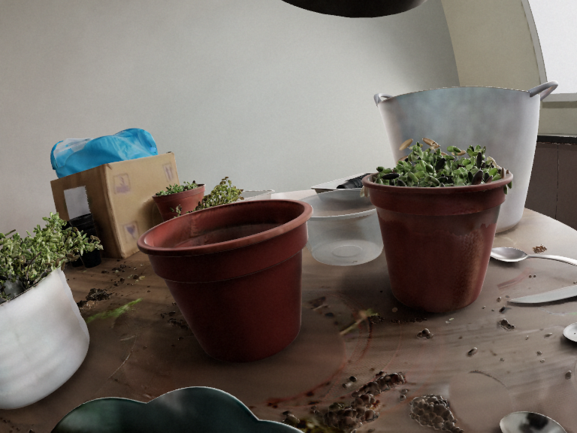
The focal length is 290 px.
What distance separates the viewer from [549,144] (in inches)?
34.28

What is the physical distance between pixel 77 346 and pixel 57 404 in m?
0.06

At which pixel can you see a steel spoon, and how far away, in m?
[521, 255], 0.283 m

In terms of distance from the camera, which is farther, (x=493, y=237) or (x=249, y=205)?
(x=249, y=205)

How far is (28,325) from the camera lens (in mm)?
160

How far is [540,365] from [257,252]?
23.0 cm

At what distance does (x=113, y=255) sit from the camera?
1.812 ft

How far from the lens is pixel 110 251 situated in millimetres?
552

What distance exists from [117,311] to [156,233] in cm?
17.3

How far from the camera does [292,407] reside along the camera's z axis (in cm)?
16.9

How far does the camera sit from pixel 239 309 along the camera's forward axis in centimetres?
19.6

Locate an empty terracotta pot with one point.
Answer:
[249,296]

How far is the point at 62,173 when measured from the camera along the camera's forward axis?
575mm

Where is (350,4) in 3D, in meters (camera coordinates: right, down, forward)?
(0.023, -0.079, 0.086)

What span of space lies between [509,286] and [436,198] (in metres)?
0.16

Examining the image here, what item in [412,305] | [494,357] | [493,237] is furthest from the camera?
[412,305]

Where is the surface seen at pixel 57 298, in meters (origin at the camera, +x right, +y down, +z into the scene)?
(-0.217, 0.077, 0.203)

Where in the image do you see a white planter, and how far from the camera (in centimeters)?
[30, 328], 16.1 centimeters

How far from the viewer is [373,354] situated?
0.682 ft

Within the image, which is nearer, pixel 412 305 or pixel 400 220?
pixel 400 220
